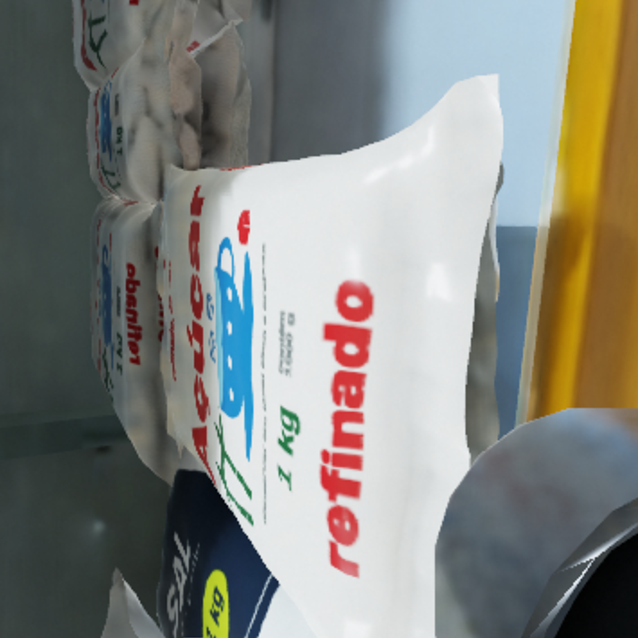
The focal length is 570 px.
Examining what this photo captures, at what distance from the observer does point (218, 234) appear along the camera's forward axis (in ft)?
0.699

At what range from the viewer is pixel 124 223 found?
1.191ft

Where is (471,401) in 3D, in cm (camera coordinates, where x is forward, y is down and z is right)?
(16.4, 2.4, 4.4)

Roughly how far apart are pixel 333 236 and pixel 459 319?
1.53 inches

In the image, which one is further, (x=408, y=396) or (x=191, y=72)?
(x=191, y=72)

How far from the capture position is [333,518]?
152 mm

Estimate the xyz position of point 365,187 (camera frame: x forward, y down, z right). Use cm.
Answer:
(14.1, -3.3, 1.2)

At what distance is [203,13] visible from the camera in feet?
1.242

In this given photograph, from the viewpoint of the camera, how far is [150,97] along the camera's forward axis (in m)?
0.332

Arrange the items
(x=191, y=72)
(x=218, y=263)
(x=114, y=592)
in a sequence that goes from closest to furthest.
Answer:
(x=218, y=263) < (x=114, y=592) < (x=191, y=72)

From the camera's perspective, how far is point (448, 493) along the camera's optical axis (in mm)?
141

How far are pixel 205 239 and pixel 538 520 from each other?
0.729 ft

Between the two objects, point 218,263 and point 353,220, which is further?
point 218,263

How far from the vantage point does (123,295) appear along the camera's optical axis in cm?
35.8

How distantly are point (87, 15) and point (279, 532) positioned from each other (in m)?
0.396

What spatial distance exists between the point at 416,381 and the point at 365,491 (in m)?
0.031

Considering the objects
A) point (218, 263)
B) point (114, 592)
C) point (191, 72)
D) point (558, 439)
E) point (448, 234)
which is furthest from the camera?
point (191, 72)

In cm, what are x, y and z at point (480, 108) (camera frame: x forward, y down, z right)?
(13.1, -5.0, 3.8)

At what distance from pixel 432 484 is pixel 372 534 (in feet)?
0.065

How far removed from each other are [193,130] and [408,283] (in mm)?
256

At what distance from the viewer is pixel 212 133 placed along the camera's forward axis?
1.200 feet

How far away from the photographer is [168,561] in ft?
1.008
